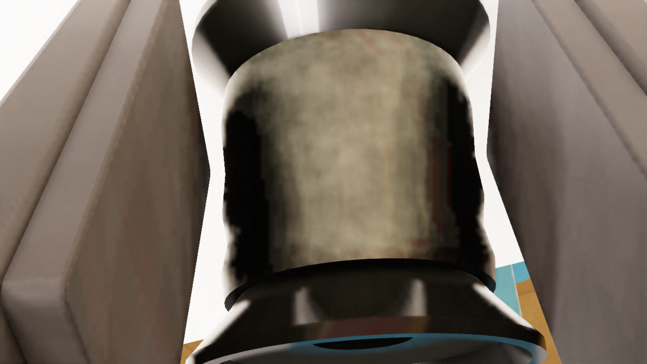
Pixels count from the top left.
(1) Please report the distance between the lens and point (444,197).
Solution: Its depth is about 0.061 meters.
(2) between point (400,34) and point (24,257) which is further from camera
Solution: The farther one is point (400,34).
(3) Can you estimate how far point (236,124) is from point (444,197)?
Solution: Looks like 0.020 meters.
